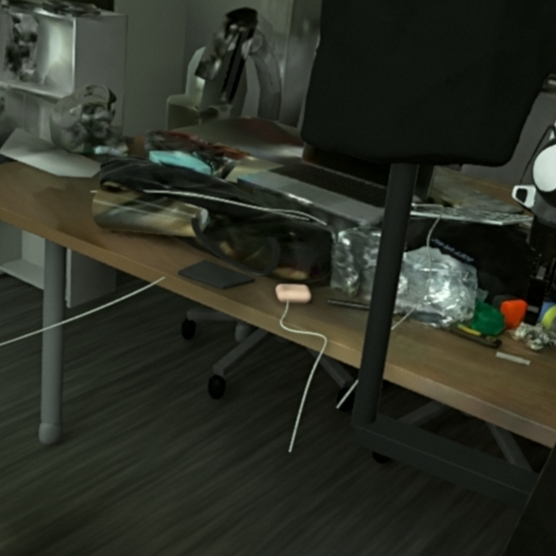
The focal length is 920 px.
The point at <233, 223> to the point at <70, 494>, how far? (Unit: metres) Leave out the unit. 0.85
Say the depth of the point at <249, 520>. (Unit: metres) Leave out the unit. 2.20
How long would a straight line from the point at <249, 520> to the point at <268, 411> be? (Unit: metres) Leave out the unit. 0.50
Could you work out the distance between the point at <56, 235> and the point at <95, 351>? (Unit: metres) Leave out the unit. 1.06
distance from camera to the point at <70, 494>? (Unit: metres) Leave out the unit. 2.22
